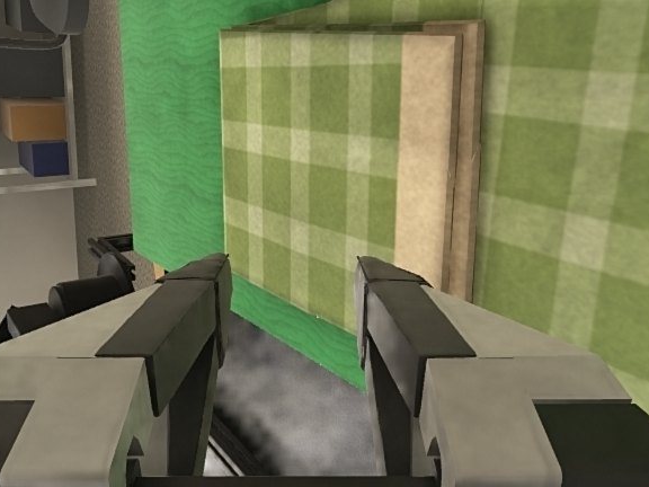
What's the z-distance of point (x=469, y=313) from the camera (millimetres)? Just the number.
112
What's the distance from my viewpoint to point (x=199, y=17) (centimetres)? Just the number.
37.9
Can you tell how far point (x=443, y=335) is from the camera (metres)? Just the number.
0.098
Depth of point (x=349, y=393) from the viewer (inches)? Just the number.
17.4
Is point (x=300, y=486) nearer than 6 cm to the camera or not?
nope
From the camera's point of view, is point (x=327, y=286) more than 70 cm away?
nope
